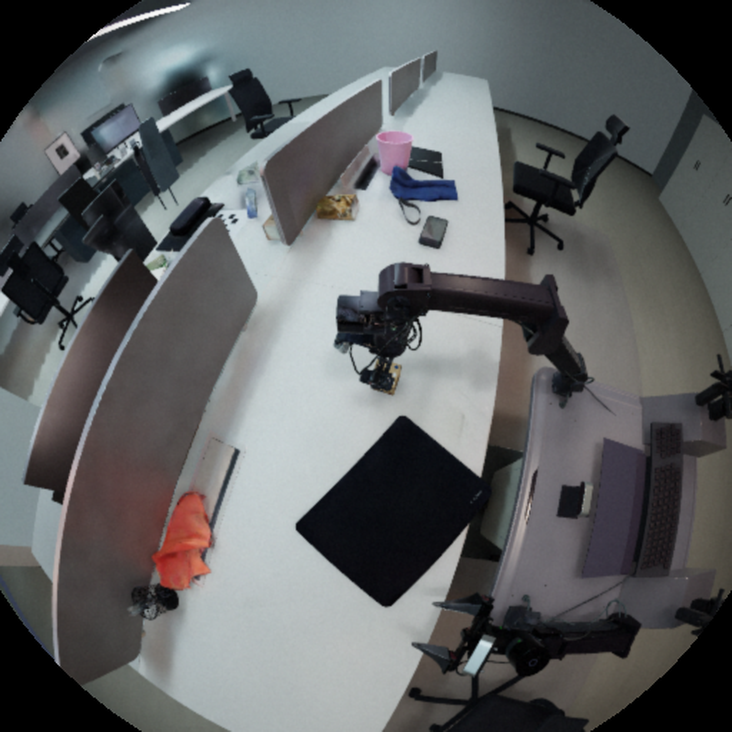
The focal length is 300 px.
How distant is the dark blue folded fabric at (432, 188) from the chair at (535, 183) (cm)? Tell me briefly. Estimated: 114.9 cm.
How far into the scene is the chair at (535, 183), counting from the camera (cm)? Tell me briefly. About 151.7 cm.
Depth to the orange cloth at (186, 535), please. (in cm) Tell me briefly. 53.7 cm, roughly.
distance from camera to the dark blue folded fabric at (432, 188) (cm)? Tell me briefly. Roughly 101.8 cm from the viewpoint.
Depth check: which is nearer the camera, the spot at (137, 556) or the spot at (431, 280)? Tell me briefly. The spot at (431, 280), by the look of it.
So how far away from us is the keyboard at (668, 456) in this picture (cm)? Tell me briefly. Depth: 48.6 cm.
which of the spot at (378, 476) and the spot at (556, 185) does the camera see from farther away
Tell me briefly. The spot at (556, 185), I'd say.
